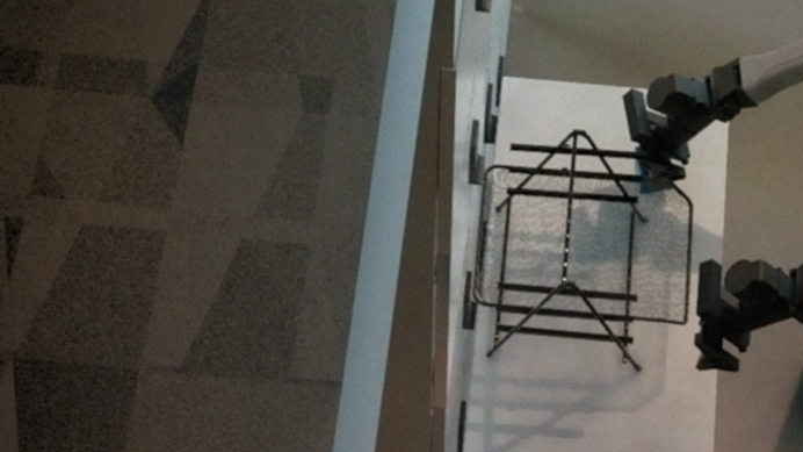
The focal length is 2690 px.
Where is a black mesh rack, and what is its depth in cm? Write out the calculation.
Location: (565, 289)
Edges: (576, 339), (595, 145)
Size in the image = √((595 − 576)² + (339 − 145)²) = 195 px
Actual size ≈ 31.5 cm
Distance from the camera = focal length × actual size / size in the image = 2690 × 31.5 / 195 = 434.5 cm
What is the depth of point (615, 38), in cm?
571.8
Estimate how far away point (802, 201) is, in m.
5.510
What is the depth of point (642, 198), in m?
4.582
